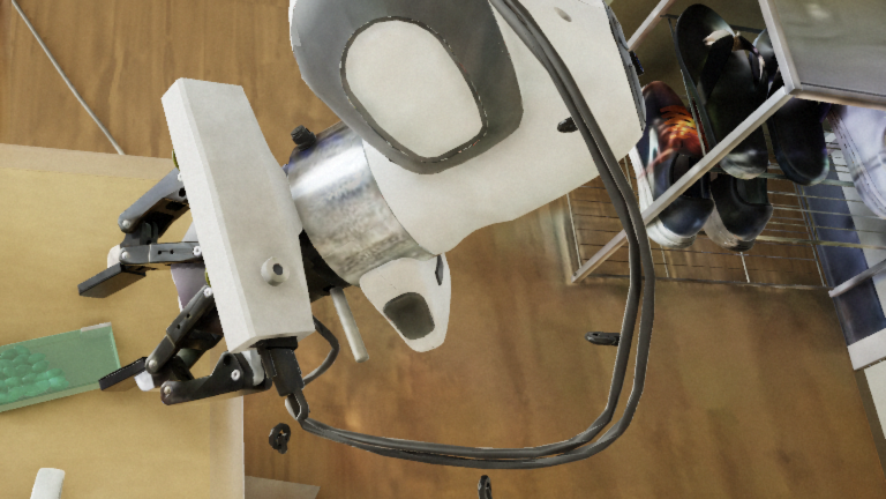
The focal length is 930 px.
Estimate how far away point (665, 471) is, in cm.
160.7
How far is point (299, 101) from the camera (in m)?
1.670
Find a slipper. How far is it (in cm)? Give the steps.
Position in the image: (715, 47)
Edge pixels: (687, 82), (761, 55)
Apparent size = sqrt((761 - 687)**2 + (82 - 55)**2) = 79 px
True size ~ 11.3 cm
Depth = focal length * true size / apparent size = 930 * 11.3 / 79 = 133.0 cm
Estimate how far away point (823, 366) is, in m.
1.841
